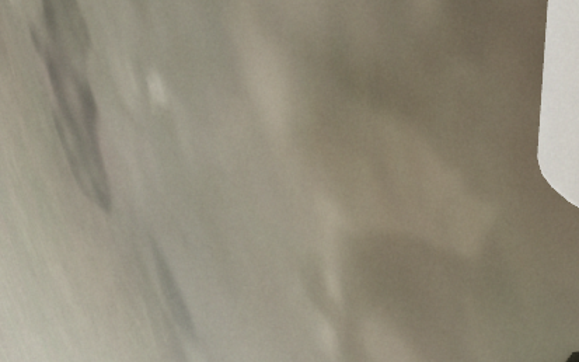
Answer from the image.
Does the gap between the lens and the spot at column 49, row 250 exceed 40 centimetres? yes
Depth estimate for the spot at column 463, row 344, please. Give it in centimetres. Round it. 24 centimetres
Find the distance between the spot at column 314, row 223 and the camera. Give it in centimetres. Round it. 30 centimetres
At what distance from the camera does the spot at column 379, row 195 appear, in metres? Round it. 0.25 metres
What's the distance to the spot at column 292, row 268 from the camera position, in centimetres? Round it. 33 centimetres
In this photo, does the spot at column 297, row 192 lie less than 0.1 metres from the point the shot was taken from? no
